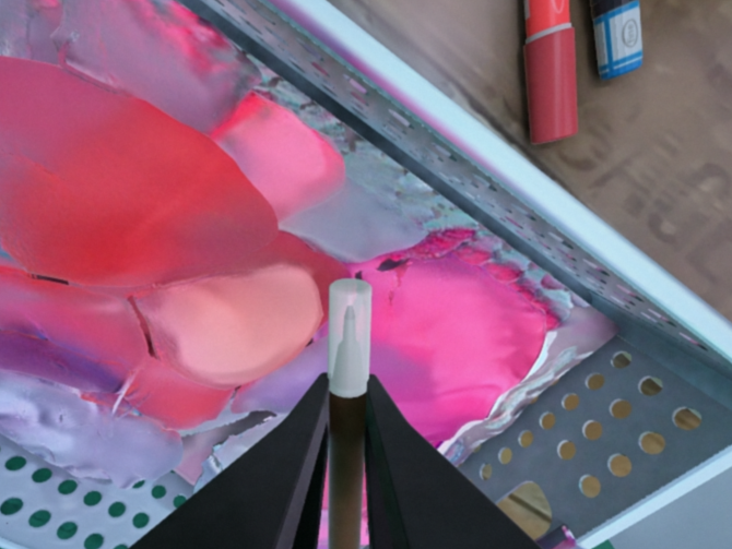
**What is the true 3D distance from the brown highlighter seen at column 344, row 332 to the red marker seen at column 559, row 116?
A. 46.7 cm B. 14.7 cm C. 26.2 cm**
B. 14.7 cm

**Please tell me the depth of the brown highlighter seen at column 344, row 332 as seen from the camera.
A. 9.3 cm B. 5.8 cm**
A. 9.3 cm

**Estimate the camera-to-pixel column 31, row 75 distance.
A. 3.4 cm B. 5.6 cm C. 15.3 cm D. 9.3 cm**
D. 9.3 cm

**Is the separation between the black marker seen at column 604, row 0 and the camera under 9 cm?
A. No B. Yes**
A. No

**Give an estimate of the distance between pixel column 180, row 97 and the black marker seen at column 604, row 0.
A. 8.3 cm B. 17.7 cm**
B. 17.7 cm

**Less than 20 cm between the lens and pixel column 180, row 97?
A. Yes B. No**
A. Yes

